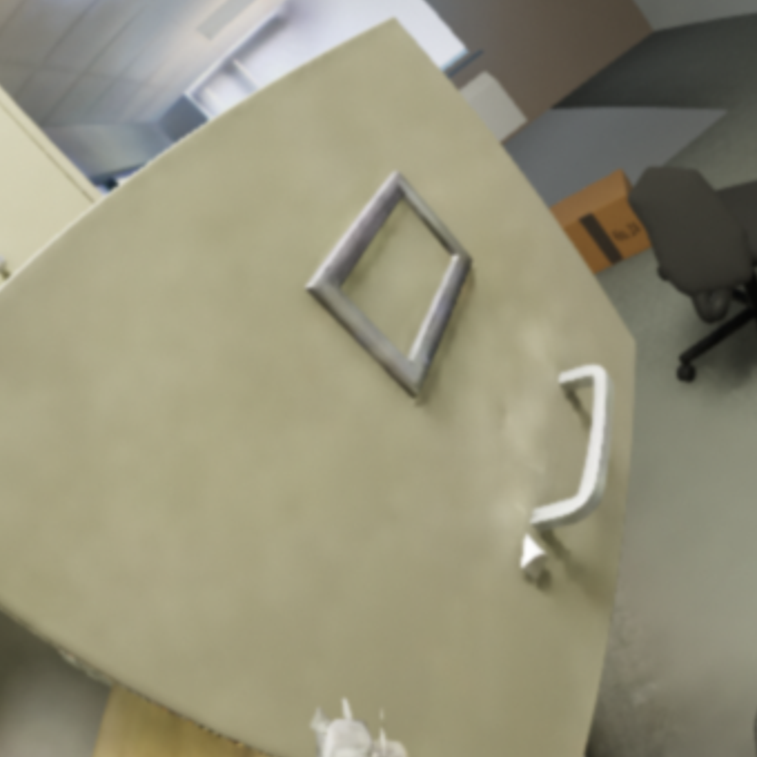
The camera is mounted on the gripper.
Euclidean distance to the beige file cabinet at pixel x=433, y=470 from fingertips: 114 millimetres
fingers-to-spot at pixel x=381, y=615 vertical offset, tool frame: 7 millimetres up
which closer to hand, the spot at pixel x=493, y=286 or the spot at pixel x=368, y=328: the spot at pixel x=368, y=328
